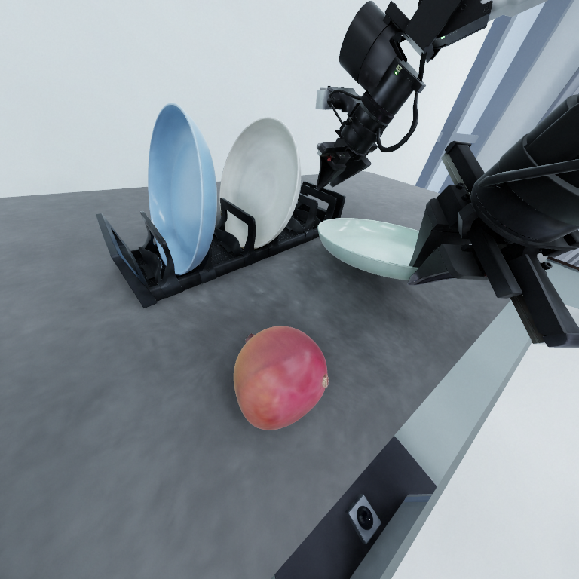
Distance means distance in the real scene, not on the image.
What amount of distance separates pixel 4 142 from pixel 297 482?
2.633 feet

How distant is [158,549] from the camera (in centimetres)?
11.5

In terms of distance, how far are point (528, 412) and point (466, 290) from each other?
189mm

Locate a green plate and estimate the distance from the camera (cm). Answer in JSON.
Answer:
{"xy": [351, 239], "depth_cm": 32.7}

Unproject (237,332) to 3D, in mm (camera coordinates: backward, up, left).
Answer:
(-228, -52, 62)

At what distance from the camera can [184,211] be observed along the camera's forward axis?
0.912 feet

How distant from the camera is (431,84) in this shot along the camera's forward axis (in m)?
0.94

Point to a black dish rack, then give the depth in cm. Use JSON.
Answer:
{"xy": [217, 261], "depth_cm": 31.6}

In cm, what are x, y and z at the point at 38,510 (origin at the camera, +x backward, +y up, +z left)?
(-12.1, -14.0, 15.9)

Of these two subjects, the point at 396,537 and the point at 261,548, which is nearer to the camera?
the point at 261,548

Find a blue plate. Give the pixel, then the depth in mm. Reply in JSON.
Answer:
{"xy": [176, 156], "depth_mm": 271}

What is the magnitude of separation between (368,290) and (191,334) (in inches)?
10.14

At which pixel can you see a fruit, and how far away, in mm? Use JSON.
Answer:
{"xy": [269, 359], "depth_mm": 129}

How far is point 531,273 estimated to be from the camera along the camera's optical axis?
11.2cm

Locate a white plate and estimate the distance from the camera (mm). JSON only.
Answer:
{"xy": [266, 183], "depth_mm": 324}

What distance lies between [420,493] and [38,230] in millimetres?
1133

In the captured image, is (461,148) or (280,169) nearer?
(461,148)

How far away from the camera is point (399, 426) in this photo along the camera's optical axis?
17.1cm

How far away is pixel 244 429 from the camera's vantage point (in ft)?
0.53

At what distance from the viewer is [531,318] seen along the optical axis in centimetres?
11.2

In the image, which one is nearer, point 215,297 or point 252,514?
point 252,514

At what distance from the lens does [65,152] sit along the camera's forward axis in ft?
1.49
